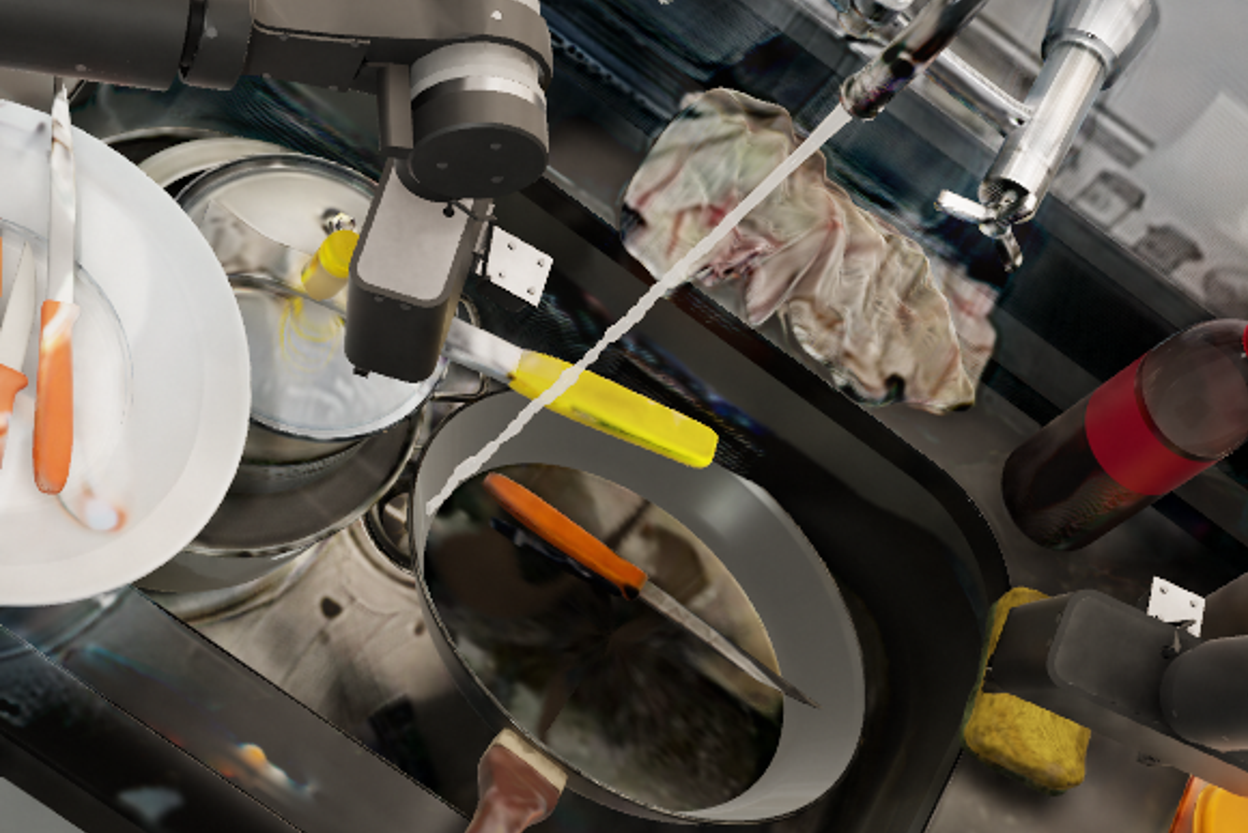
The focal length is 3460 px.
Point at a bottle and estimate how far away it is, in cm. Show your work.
Location: (1115, 466)
Edges: (1106, 383), (1176, 488)
Apparent size = sqrt((1176 - 1106)**2 + (488 - 383)**2) = 126 px
Physical size ~ 6.2 cm
Distance from the camera = focal length * physical size / apparent size = 3460 * 6.2 / 126 = 170.3 cm
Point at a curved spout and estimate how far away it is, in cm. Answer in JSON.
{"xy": [868, 95], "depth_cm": 136.0}
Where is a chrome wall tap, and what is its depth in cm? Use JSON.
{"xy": [1083, 63], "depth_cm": 159.3}
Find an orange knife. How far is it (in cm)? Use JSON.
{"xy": [52, 351], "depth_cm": 151.7}
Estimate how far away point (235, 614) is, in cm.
174.6
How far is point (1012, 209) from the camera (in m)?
1.541
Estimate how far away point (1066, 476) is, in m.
1.727
